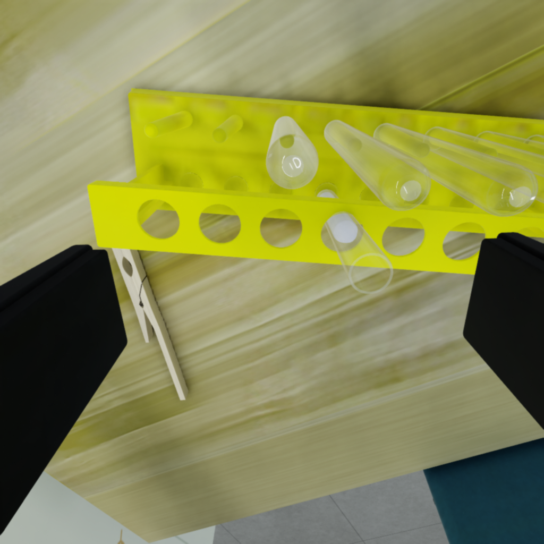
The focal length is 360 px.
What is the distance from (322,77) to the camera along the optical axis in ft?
0.756

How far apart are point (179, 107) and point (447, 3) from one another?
17.1cm

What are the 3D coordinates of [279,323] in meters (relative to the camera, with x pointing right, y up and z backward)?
(0.007, -0.046, -0.322)

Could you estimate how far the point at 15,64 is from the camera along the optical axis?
232mm

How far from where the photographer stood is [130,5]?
8.48 inches

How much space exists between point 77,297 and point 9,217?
286mm

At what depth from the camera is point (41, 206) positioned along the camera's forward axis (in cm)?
27.7

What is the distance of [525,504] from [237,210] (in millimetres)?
413

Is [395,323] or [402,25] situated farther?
[395,323]

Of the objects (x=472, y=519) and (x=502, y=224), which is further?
(x=472, y=519)

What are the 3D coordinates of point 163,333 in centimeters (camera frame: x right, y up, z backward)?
(-9.7, -5.6, -32.1)

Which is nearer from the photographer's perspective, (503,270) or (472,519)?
(503,270)

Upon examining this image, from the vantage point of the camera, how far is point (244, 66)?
22.9 cm

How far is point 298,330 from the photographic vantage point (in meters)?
0.325

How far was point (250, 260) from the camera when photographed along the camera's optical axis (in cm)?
29.3

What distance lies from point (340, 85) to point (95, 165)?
0.591ft

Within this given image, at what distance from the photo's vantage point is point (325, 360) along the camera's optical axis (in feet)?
1.119

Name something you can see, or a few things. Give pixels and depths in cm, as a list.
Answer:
- wooden test tube holder (146, 308): 30.4 cm
- empty test tube (504, 186): 9.8 cm
